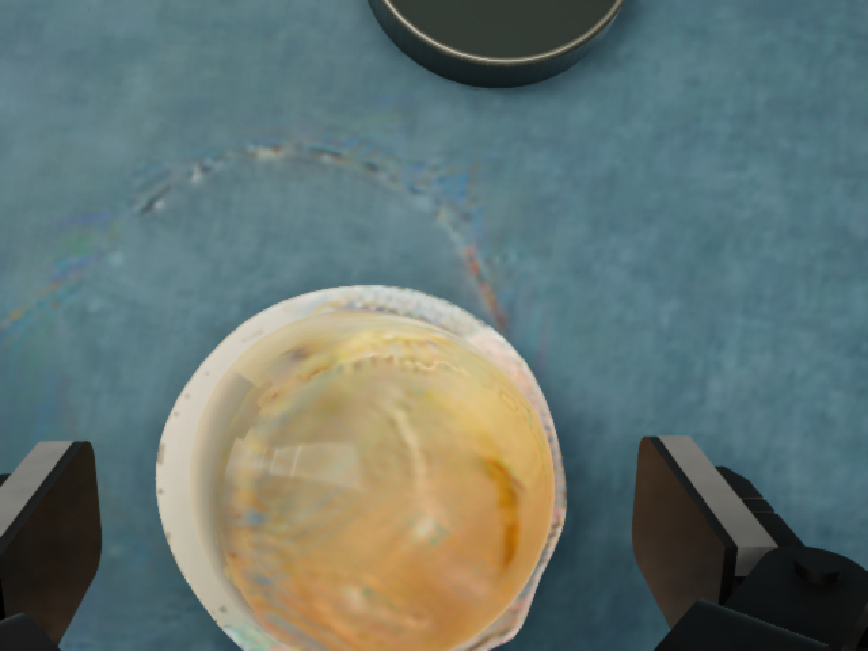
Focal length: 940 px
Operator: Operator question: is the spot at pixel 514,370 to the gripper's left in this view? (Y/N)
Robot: N
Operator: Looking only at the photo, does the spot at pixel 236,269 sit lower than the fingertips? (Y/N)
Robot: N
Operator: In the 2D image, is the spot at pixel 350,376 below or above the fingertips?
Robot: Above
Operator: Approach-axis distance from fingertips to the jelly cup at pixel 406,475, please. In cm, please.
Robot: About 1.0 cm
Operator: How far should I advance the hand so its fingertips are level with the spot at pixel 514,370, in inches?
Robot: About 2.6 in
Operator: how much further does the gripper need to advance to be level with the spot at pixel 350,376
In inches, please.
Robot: About 0.7 in
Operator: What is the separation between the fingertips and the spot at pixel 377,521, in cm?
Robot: About 1.3 cm
